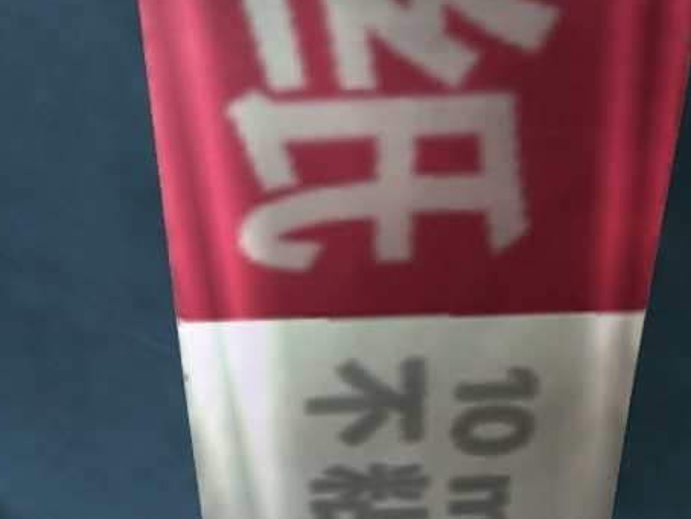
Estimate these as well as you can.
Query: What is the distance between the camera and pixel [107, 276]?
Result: It's about 19.7 cm away.
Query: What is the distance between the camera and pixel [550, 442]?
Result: It's about 9.7 cm away.
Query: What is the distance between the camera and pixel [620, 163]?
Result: It's about 8.0 cm away.
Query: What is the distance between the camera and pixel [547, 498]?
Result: It's about 10.1 cm away.
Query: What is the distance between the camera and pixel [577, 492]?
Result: It's about 10.0 cm away.
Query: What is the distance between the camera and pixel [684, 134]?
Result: It's about 17.5 cm away.
